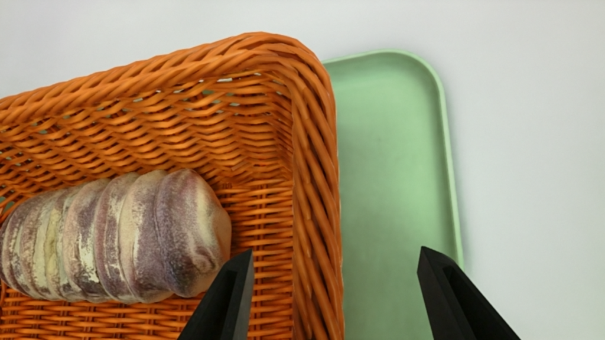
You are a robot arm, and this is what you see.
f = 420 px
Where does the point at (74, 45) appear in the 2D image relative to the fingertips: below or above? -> above
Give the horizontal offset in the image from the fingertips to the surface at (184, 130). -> left by 71 mm
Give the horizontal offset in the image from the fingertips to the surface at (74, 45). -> left by 208 mm
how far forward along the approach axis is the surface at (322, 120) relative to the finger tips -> ~50 mm
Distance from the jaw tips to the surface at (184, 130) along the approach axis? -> ~115 mm
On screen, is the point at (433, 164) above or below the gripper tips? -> above
